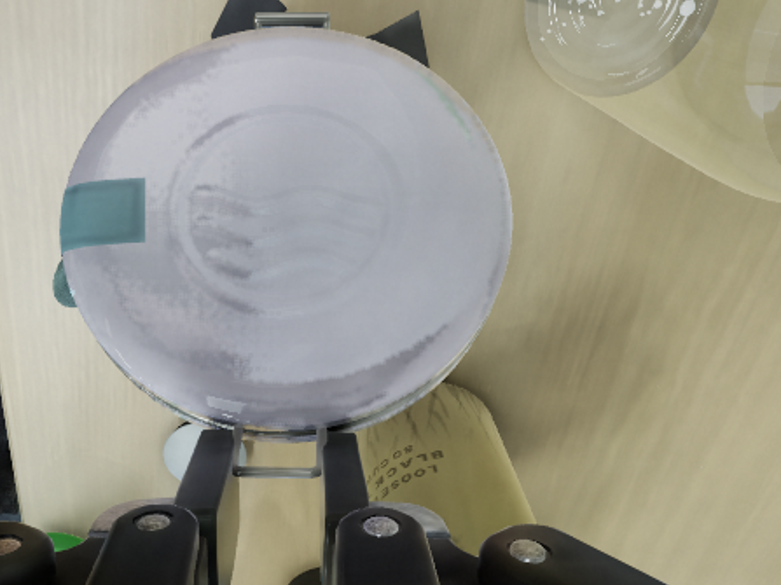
The estimated width of the pale canister at column 325, row 294 is 9.1 cm.
The camera depth at the pale canister at column 325, row 294 is 13.4 cm.
